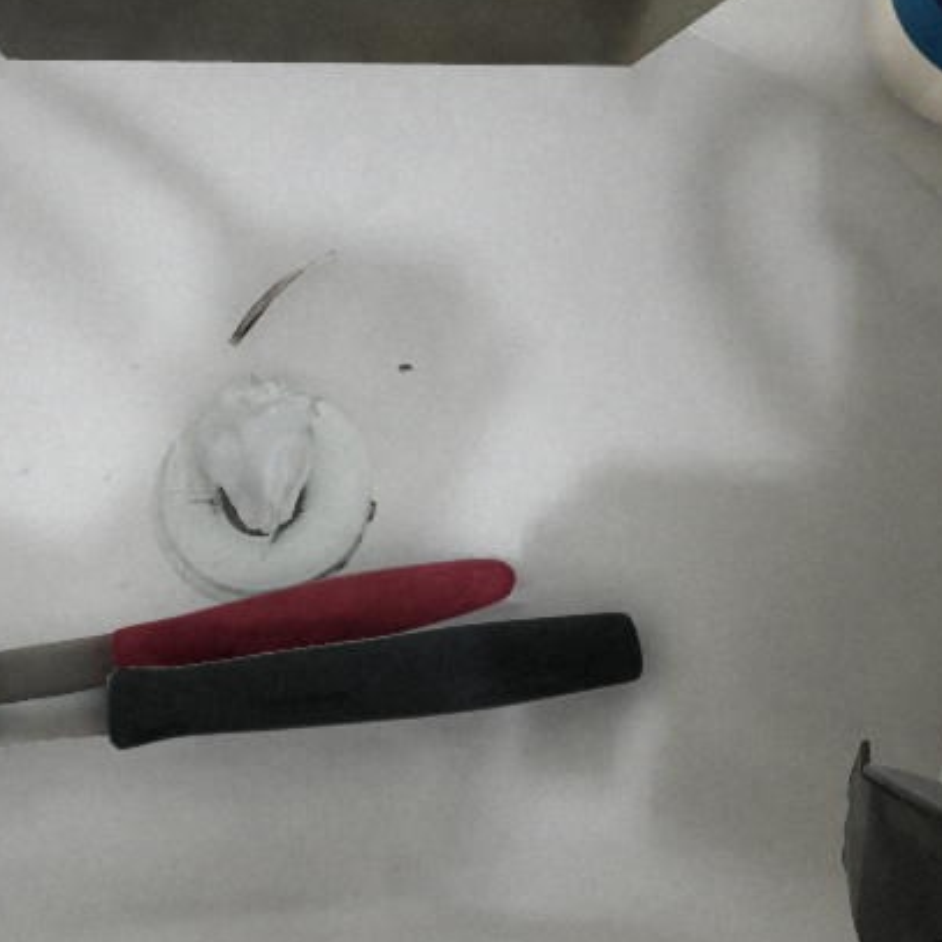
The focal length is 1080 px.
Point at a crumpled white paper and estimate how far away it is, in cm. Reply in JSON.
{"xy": [261, 430], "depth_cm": 29.2}
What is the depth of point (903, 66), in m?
0.211
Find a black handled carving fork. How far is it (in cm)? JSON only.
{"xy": [356, 687], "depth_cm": 24.0}
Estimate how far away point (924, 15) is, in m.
0.198
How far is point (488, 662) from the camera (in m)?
0.245
